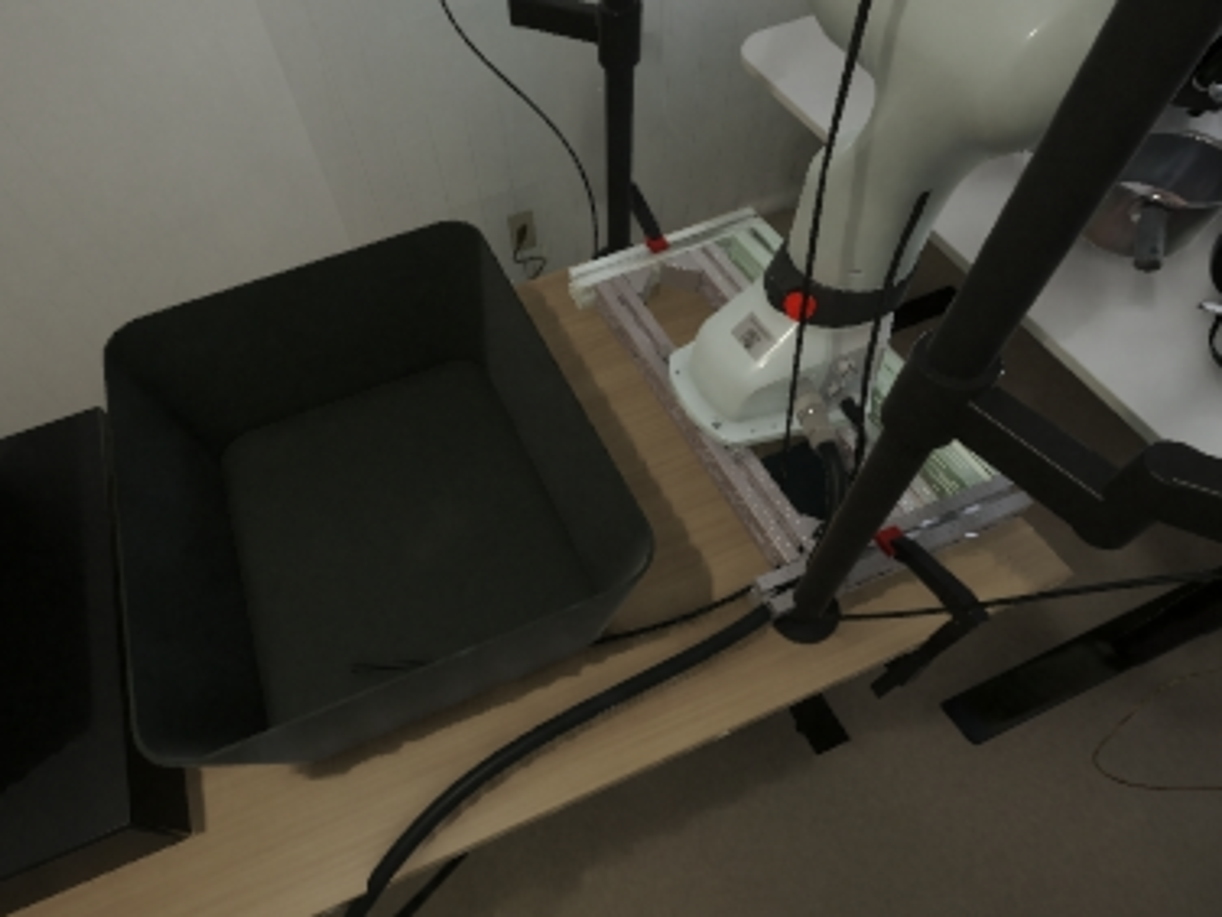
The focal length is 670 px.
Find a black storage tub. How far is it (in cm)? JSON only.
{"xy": [248, 590], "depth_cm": 67.3}
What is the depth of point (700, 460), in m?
0.710
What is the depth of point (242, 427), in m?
0.772
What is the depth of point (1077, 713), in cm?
123.8
